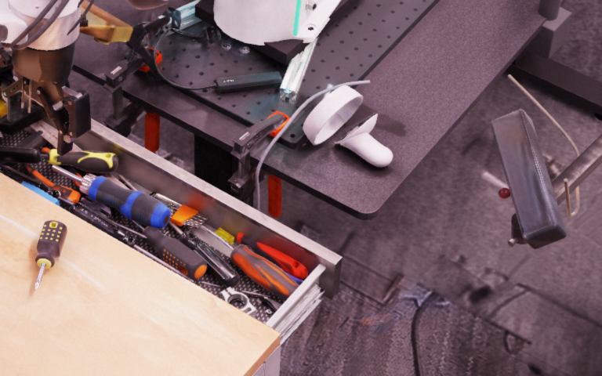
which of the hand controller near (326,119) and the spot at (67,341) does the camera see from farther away The hand controller near (326,119).
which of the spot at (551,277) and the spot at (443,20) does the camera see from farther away The spot at (551,277).
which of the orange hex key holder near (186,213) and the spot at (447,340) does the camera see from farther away The spot at (447,340).
